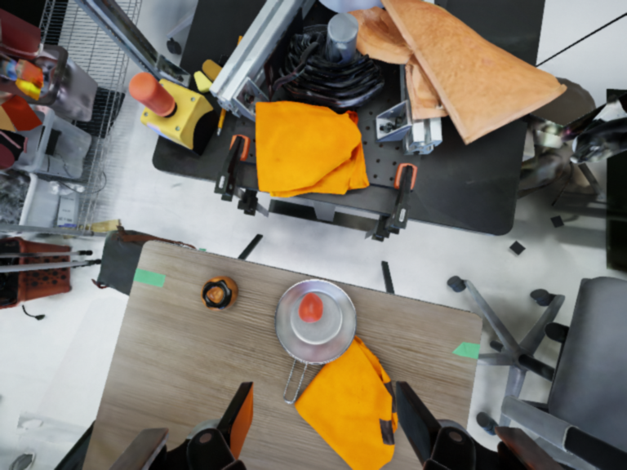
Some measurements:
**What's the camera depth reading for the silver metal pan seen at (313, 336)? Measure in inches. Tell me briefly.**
Depth: 14.2 in.

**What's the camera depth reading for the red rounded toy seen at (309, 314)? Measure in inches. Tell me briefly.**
It's 12.8 in away.

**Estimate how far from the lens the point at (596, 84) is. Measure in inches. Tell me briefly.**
40.9 in, roughly.

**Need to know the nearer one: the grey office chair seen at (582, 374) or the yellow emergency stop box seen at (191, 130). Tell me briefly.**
Should be the yellow emergency stop box.

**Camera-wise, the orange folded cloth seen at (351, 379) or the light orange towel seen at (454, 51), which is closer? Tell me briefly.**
The light orange towel is the nearer one.

